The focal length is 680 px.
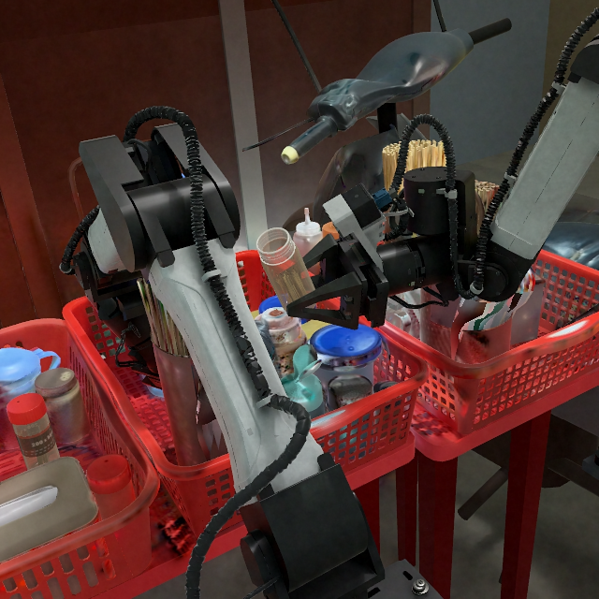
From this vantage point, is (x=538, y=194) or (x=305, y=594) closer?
(x=305, y=594)

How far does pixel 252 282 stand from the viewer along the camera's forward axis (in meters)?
1.146

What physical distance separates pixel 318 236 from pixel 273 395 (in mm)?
623

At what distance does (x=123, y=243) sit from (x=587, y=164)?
0.420m

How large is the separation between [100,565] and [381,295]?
381 mm

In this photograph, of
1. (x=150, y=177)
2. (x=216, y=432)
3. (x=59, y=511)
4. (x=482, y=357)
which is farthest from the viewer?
(x=482, y=357)

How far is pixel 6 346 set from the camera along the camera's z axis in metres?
1.375

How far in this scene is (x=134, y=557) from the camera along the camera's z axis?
67.7 centimetres

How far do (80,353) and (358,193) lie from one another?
0.460 m

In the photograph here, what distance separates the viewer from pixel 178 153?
1.845ft

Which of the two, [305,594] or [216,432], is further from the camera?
[216,432]

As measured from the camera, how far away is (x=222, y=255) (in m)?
0.527

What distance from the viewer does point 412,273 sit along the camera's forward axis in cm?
72.9

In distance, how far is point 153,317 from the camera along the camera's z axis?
709 millimetres

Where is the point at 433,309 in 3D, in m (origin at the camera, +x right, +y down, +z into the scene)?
(0.172, 0.013, 0.875)

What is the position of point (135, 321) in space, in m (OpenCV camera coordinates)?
(-0.191, 0.026, 0.792)

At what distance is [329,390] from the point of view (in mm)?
792
